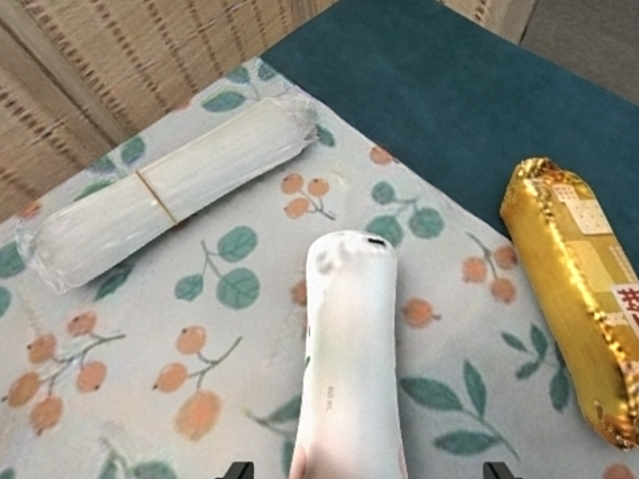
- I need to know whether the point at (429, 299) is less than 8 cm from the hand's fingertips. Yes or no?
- No
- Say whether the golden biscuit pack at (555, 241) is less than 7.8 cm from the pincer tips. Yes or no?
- No
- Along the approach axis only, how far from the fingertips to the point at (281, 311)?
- 14.0 cm
